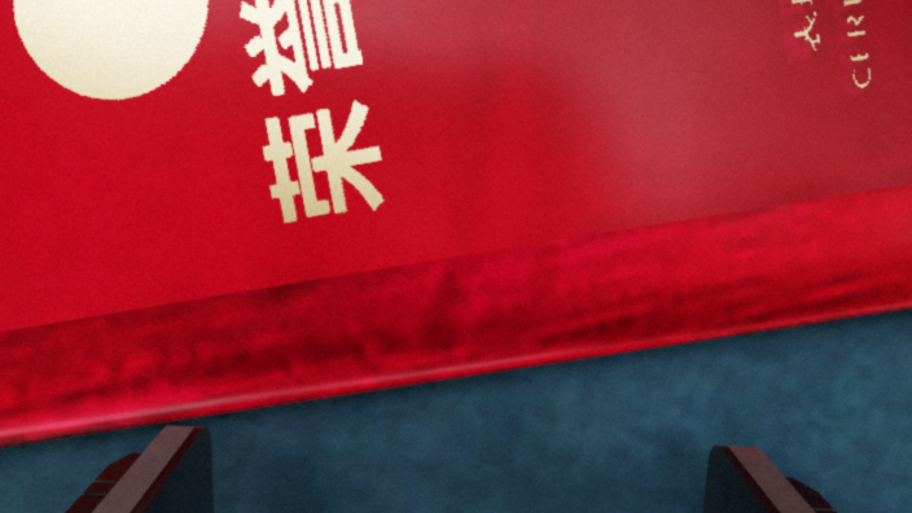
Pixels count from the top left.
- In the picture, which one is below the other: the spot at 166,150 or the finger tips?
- The finger tips
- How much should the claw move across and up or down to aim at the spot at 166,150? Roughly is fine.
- Left by 0.05 m and up by 0.06 m
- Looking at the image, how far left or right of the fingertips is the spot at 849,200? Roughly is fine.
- Right by 0.07 m
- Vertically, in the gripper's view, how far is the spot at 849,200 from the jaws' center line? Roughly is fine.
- Up by 0.05 m
